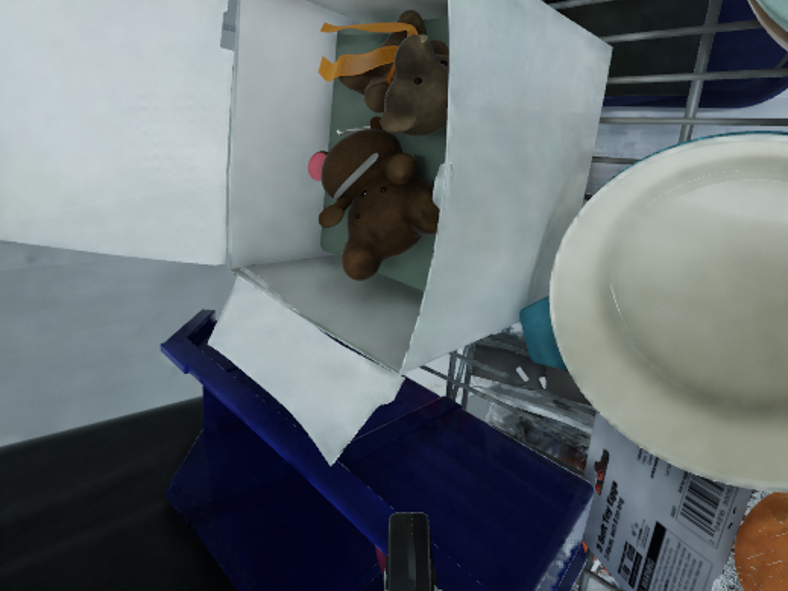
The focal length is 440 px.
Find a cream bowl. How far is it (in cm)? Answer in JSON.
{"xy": [737, 325], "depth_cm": 20.0}
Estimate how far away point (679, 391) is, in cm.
21.6
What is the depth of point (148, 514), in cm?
34.7
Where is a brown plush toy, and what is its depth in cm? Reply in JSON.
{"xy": [377, 210], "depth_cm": 19.6}
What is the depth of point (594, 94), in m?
0.219
